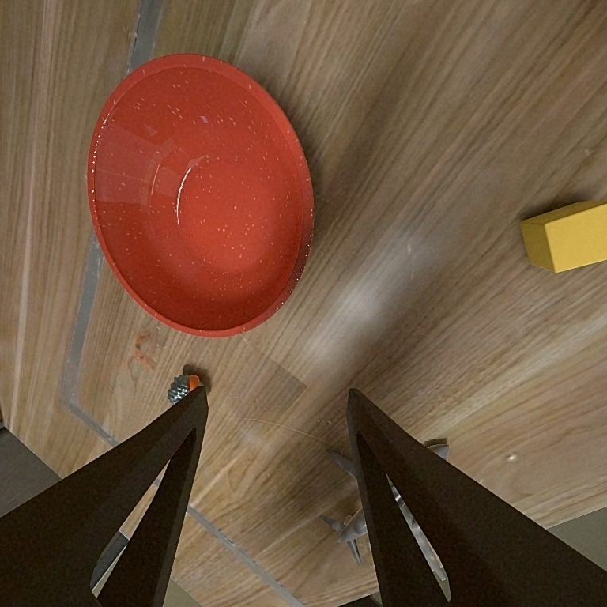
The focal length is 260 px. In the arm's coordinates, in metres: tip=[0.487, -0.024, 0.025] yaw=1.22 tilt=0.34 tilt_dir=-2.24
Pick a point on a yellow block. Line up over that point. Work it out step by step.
Yellow block: pixel (552, 251)
Going straight down, the gripper lands at: (327, 305)
Gap right in the image ≈ 0.115 m
Gap up in the image ≈ 0.053 m
Image right, in the arm's axes = (cos(yaw), sin(yaw)) = (cos(1.22), sin(1.22)) = (0.344, 0.939)
Image up, in the arm's axes = (-sin(yaw), cos(yaw)) = (-0.939, 0.344)
Move = gap right × image right + gap up × image up = 0.115 × (0.344, 0.939) + 0.053 × (-0.939, 0.344) = (-0.010, 0.126) m
Goal = tip + move = (0.487, -0.024) + (-0.010, 0.126) = (0.477, 0.102) m
Distance to move = √((-0.010)² + 0.126²) = 0.126 m
Already lined up (within 0.02 m)? 0.126 ≥ 0.02, so no
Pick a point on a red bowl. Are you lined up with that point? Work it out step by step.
Red bowl: pixel (172, 242)
Going straight down, the gripper lands at: (327, 305)
Gap right in the image ≈ -0.134 m
Gap up in the image ≈ 0.045 m
Image right, in the arm's axes = (cos(yaw), sin(yaw)) = (cos(1.22), sin(1.22)) = (0.344, 0.939)
Image up, in the arm's axes = (-sin(yaw), cos(yaw)) = (-0.939, 0.344)
Move = gap right × image right + gap up × image up = -0.134 × (0.344, 0.939) + 0.045 × (-0.939, 0.344) = (-0.088, -0.110) m
Goal = tip + move = (0.487, -0.024) + (-0.088, -0.110) = (0.399, -0.134) m
Distance to move = √((-0.088)² + (-0.110)²) = 0.141 m
Lined up (within 0.02 m)? 0.141 ≥ 0.02, so no
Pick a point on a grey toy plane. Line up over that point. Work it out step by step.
Grey toy plane: pixel (354, 529)
Going straight down, the gripper lands at: (327, 305)
Gap right in the image ≈ 0.042 m
Gap up in the image ≈ -0.190 m
Image right, in the arm's axes = (cos(yaw), sin(yaw)) = (cos(1.22), sin(1.22)) = (0.344, 0.939)
Image up, in the arm's axes = (-sin(yaw), cos(yaw)) = (-0.939, 0.344)
Move = gap right × image right + gap up × image up = 0.042 × (0.344, 0.939) + (-0.190) × (-0.939, 0.344) = (0.193, -0.026) m
Goal = tip + move = (0.487, -0.024) + (0.193, -0.026) = (0.680, -0.050) m
Distance to move = √(0.193² + (-0.026)²) = 0.195 m
Already lined up (within 0.02 m)? 0.195 ≥ 0.02, so no
